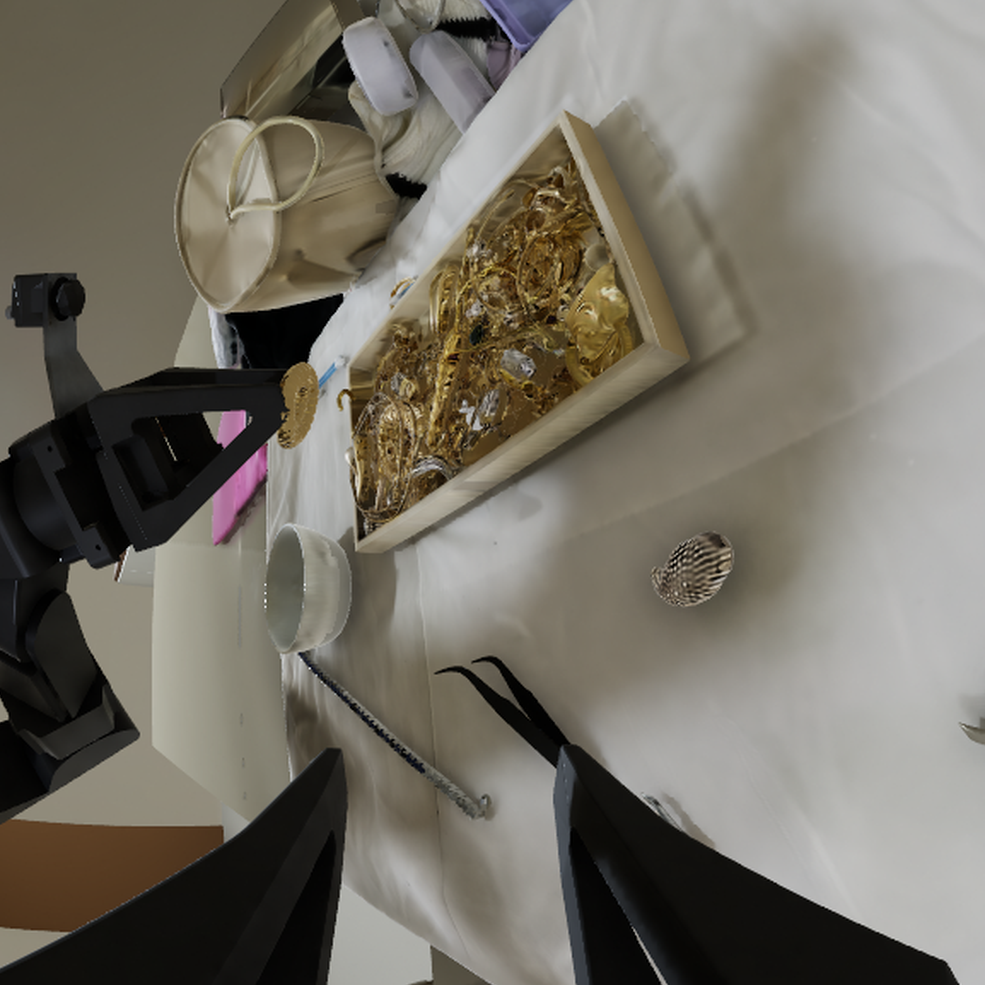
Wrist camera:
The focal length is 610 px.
How far does the arm still need to advance before the fingertips are even with the ribbed gold jewellery at pixel (x=301, y=410)?
=> 0.183 metres
So is the round beige bag at pixel (x=294, y=178) left of the fingers, or right of them?
=> left
sideways move needed to align with the white bowl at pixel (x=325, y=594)?
=> 0.067 metres left
Tell me the up/down offset of the ribbed gold jewellery at pixel (x=301, y=410) relative to the end effector's line of sight in the wrist image.
=> 0.027 metres up
Would the tool's pointing direction hit within 0.05 metres of the point at (x=717, y=402)? Answer yes or no.
=> no
quick check: the ribbed gold jewellery at pixel (x=301, y=410) left or right of the tool tip
=> left
Should the gripper go up or down in the onboard camera view so it's aimed squarely at the round beige bag at pixel (x=294, y=178)?
=> up
